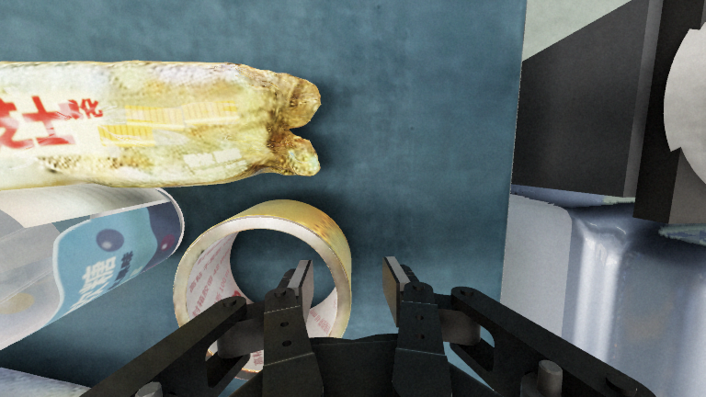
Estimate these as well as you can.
| measured fingertip distance to the spot at pixel <100, 347> (m) | 0.191 |
| measured fingertip distance to the spot at pixel <575, 269> (m) | 0.247 |
| measured fingertip distance to the spot at pixel <622, 226> (m) | 0.275 |
